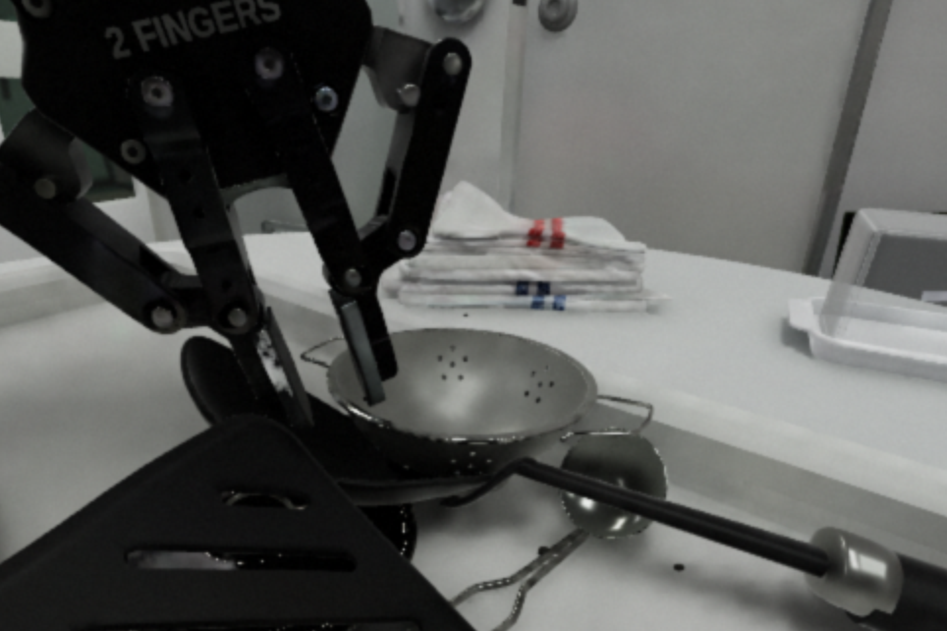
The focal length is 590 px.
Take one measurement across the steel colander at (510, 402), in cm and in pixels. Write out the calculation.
True size ≈ 10.7 cm
Opposite edges: (335, 402), (641, 402)
Size in the image = 641 - 335 = 306 px
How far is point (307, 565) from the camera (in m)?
0.171
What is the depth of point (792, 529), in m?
0.199
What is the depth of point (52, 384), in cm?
28.2
